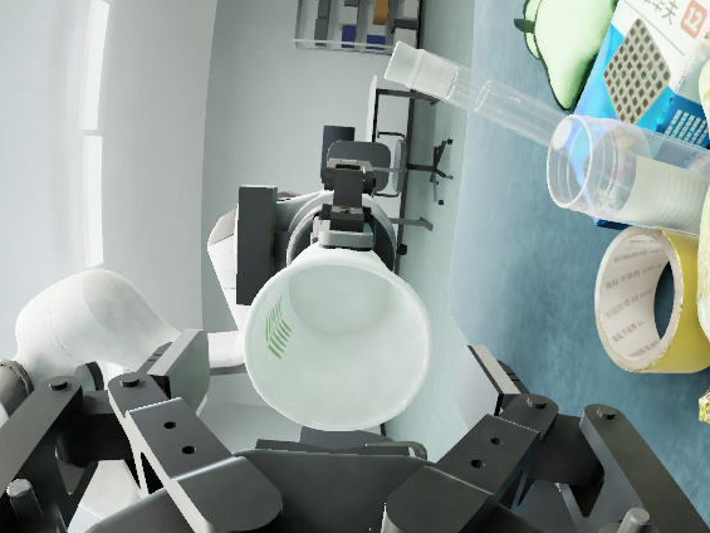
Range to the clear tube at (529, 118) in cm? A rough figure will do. about 20 centimetres
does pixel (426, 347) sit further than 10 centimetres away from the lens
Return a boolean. true
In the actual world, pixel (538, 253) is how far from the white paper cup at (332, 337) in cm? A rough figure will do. about 34 centimetres
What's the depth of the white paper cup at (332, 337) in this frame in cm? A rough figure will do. about 24 centimetres
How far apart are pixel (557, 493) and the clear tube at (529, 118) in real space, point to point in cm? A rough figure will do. about 51 centimetres
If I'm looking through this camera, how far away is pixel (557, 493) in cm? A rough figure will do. about 50 centimetres
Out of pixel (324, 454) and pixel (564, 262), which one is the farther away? pixel (564, 262)
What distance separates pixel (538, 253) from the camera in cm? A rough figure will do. about 49 centimetres
